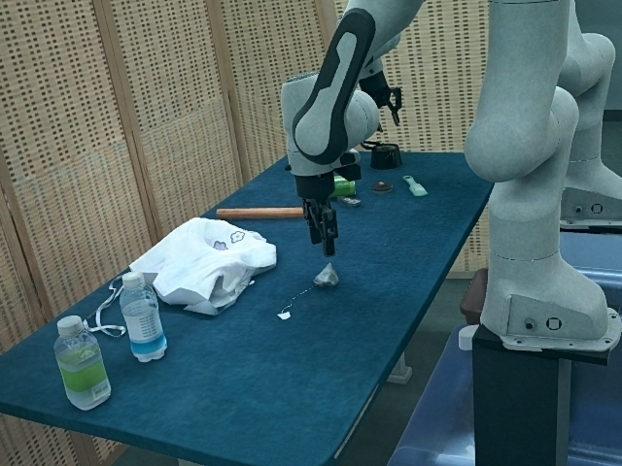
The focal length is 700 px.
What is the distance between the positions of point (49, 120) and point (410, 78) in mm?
1327

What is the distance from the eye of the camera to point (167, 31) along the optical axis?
2163 millimetres

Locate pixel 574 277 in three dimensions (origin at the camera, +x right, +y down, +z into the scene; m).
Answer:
(0.422, 0.071, 1.113)

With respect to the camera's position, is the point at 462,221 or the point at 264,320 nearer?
the point at 264,320

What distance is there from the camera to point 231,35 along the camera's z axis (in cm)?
240.1

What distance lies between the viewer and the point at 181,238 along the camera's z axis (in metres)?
1.506

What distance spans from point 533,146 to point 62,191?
4.234ft

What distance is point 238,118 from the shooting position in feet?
8.177

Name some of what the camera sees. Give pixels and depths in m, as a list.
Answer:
- tea bag (329,281): 1.379 m
- clear bottle (86,387): 1.083 m
- white cloth bag (190,277): 1.398 m
- black kettle (387,157): 2.016 m
- brown wooden stick (283,211): 1.753 m

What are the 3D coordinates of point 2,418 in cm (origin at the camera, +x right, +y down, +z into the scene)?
(-74.2, 44.7, 167.4)

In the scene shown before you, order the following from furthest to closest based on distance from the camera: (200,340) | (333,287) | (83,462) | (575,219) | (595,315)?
1. (83,462)
2. (575,219)
3. (333,287)
4. (200,340)
5. (595,315)

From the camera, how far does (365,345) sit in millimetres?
1184

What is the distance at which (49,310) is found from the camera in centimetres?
180.0

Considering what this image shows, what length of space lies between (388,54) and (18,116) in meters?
1.353

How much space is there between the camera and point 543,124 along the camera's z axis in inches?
38.47

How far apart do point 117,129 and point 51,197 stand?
31.1 centimetres

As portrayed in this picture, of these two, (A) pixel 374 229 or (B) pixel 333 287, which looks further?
(A) pixel 374 229

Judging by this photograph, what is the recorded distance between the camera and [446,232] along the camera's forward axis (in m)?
1.575
